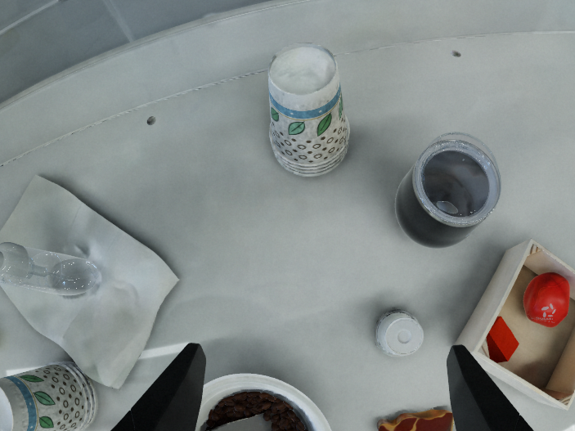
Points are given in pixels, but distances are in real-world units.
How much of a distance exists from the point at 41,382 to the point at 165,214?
0.804 feet

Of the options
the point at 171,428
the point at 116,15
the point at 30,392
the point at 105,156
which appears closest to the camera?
the point at 171,428

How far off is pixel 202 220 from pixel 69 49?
0.265m

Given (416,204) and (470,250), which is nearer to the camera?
(416,204)

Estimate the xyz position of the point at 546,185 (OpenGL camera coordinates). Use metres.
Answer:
(0.324, 0.040, -0.401)

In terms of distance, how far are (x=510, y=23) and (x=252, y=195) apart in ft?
1.491

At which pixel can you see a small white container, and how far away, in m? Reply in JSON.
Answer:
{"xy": [391, 338], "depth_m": 0.332}

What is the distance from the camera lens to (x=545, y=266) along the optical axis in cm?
34.2

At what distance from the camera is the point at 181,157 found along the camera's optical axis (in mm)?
466

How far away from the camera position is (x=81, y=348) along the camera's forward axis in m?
0.403

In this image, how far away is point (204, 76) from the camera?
18.79 inches

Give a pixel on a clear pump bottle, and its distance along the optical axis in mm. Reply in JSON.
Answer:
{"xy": [72, 281], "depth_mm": 388}

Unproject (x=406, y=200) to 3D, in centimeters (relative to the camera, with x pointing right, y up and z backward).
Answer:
(10.7, 1.4, -33.3)

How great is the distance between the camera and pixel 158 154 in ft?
1.548

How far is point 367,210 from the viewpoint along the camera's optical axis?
420 mm

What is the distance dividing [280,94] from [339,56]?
21.7 cm

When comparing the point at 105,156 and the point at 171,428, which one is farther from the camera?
the point at 105,156

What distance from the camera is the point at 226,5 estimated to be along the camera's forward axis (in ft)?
1.257

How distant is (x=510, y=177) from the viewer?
41.0 cm
